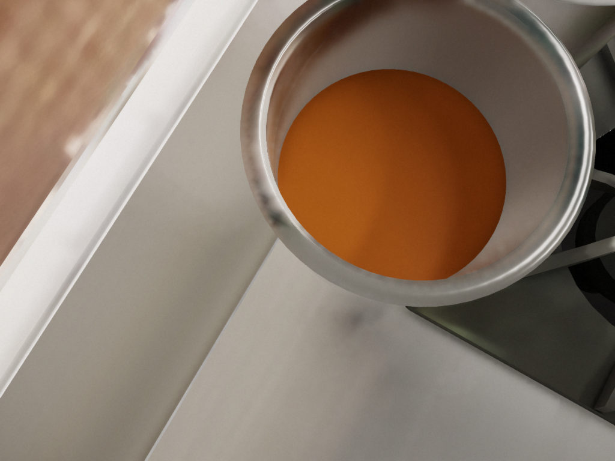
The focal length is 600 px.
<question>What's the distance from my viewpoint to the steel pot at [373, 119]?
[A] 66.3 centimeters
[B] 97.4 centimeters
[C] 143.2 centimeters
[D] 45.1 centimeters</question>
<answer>D</answer>
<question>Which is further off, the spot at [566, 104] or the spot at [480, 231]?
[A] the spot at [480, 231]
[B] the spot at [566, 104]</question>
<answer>A</answer>
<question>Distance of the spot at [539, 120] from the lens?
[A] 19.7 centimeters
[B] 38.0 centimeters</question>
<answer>B</answer>
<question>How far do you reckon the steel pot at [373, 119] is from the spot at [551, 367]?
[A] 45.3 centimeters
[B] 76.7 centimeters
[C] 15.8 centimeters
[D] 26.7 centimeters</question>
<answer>D</answer>
